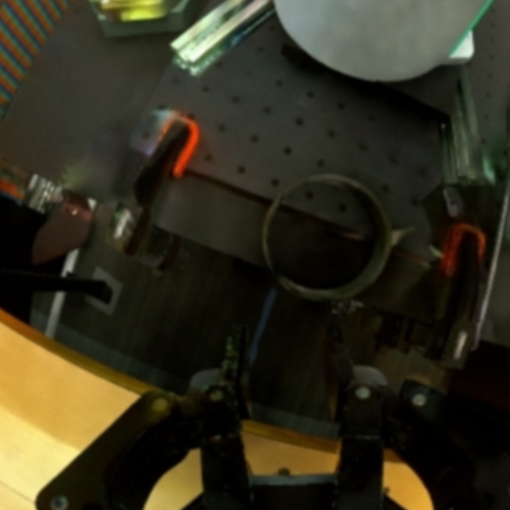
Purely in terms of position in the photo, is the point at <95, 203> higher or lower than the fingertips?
higher

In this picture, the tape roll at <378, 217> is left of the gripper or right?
right

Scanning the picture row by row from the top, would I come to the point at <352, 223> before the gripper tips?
yes

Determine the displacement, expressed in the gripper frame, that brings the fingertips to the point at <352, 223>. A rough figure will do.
0.05 m to the right / 0.02 m up / 0.11 m forward

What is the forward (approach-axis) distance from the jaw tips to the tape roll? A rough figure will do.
~0.09 m

